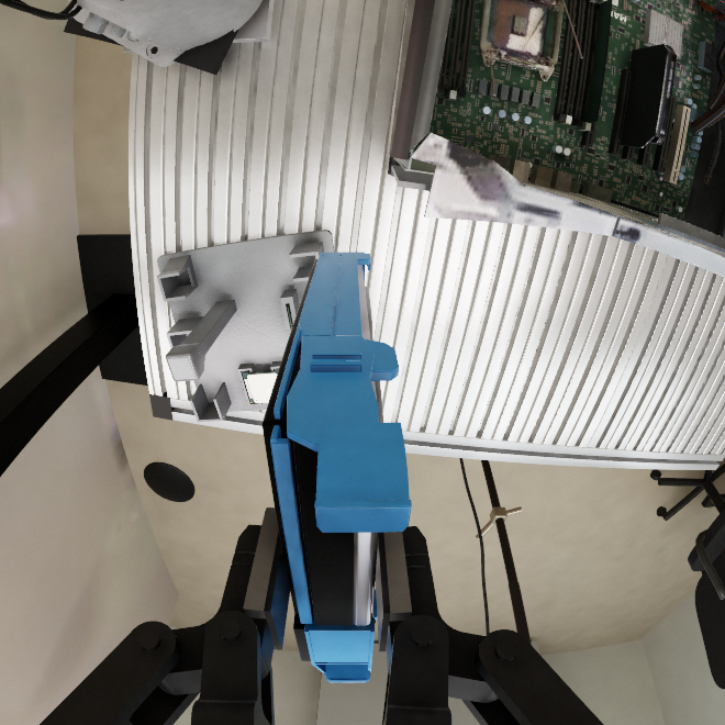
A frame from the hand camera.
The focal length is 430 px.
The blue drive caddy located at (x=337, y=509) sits 2.5 inches from the camera.
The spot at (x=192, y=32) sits 11.0 inches from the camera.
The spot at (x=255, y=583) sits 3.6 inches from the camera.
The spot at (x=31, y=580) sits 40.1 inches from the camera.
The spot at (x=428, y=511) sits 72.7 inches from the camera.
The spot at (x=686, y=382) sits 20.1 inches from the camera.
